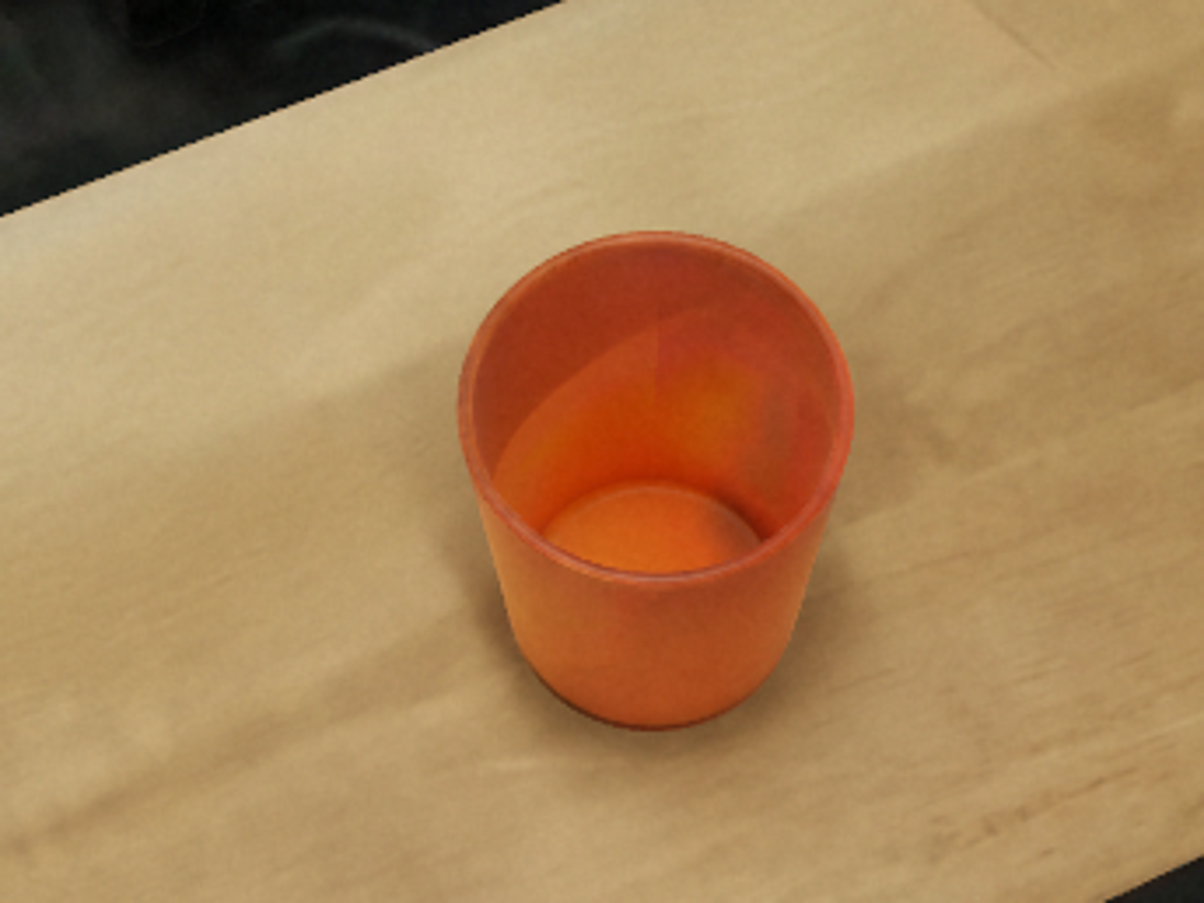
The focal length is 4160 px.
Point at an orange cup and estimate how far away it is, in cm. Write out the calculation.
Pixel: (673, 547)
Endpoints: (606, 235), (738, 703)
Size in pixels = √((738 - 606)² + (703 - 235)²) = 486 px
Actual size ≈ 10.0 cm
Distance = focal length · actual size / size in pixels = 4160 · 10.0 / 486 = 85.6 cm
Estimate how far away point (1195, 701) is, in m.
0.851
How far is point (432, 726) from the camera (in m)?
0.852
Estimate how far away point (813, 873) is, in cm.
83.5
